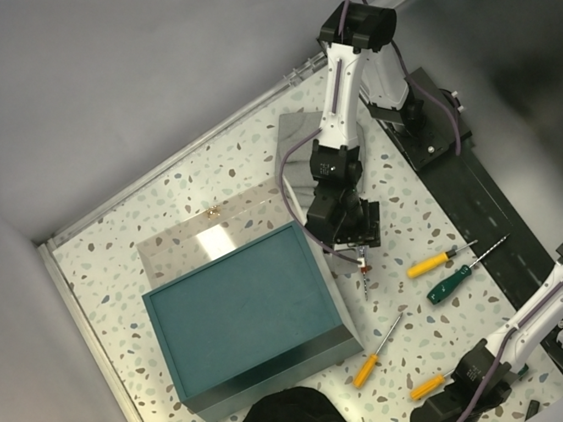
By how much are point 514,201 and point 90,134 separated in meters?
0.837

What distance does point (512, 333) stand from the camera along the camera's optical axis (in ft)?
7.156

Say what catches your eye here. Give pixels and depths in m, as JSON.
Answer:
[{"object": "yellow screwdriver", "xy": [420, 389], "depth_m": 2.630}, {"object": "teal box", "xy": [215, 321], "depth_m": 2.644}, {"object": "green screwdriver", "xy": [438, 298], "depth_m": 2.679}]

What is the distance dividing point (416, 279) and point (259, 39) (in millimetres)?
585

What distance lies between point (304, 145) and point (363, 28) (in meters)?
0.478

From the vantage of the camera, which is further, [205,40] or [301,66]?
[301,66]

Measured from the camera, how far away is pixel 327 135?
249.5cm

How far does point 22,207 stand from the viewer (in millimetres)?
2928

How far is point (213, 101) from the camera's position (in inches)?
117.54

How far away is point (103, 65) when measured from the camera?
2719mm

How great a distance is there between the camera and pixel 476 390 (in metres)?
2.204

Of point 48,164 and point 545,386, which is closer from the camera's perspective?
point 545,386

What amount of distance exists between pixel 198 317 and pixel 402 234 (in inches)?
16.88

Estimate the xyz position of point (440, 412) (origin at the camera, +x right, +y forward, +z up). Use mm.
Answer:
(238, 2176, -303)

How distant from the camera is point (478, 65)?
9.405 ft

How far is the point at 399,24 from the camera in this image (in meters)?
2.956

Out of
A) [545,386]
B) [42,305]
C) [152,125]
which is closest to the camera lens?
[545,386]

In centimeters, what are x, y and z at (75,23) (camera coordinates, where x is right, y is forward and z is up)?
(-36.9, 259.3, 33.5)
